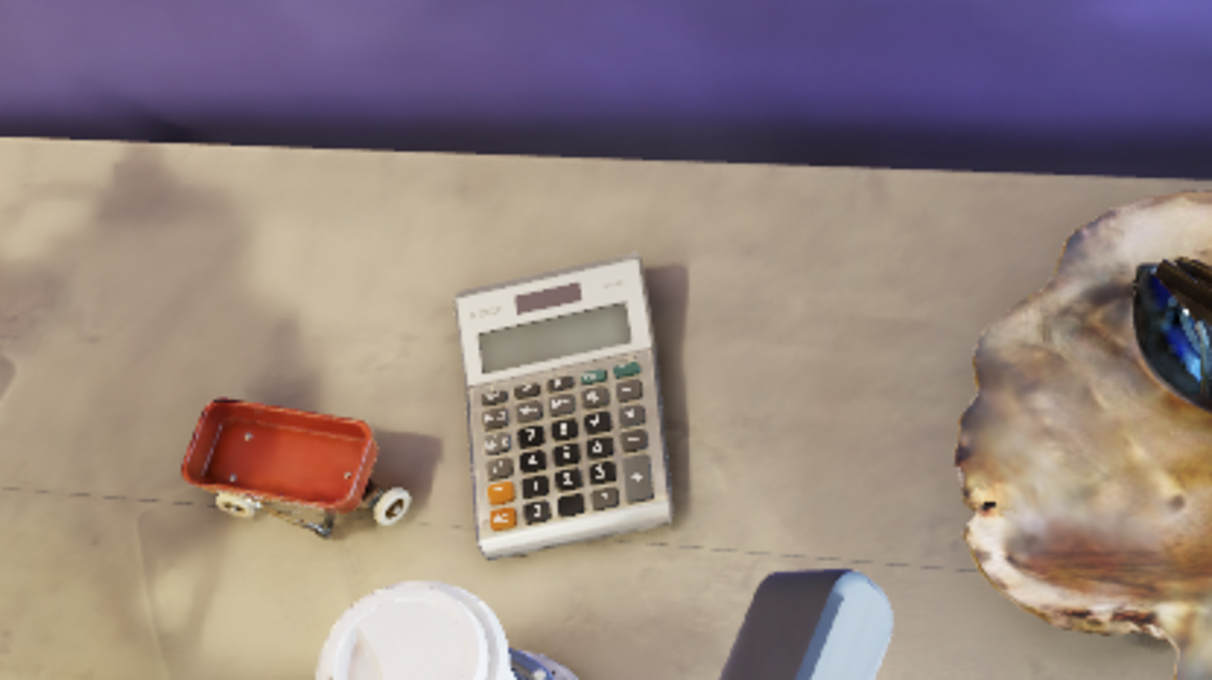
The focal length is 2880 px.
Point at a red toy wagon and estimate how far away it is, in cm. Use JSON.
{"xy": [273, 436], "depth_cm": 149.1}
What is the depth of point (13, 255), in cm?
163.4
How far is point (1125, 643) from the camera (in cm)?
132.8
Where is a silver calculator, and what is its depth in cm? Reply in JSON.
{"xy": [591, 375], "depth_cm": 146.1}
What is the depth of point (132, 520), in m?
1.521
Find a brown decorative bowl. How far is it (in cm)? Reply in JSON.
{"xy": [1175, 547], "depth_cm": 132.2}
